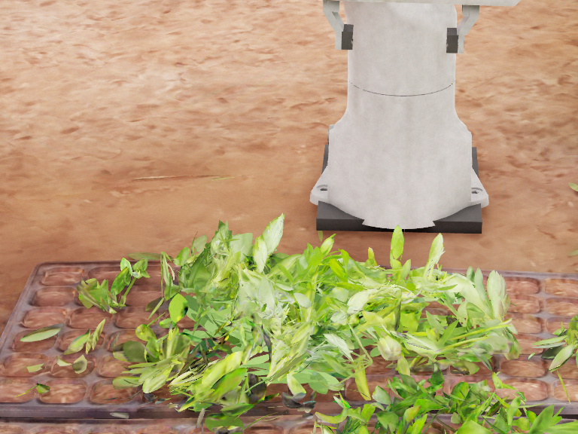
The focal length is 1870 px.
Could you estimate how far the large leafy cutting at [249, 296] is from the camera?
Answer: 152 centimeters
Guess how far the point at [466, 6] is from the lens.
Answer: 153 centimeters
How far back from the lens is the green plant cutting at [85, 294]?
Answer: 169 centimeters
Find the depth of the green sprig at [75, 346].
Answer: 162 centimeters
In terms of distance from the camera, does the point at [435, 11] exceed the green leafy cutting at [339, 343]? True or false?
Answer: True
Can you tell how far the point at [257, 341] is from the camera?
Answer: 151 centimeters
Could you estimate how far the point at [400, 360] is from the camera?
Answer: 155 centimeters
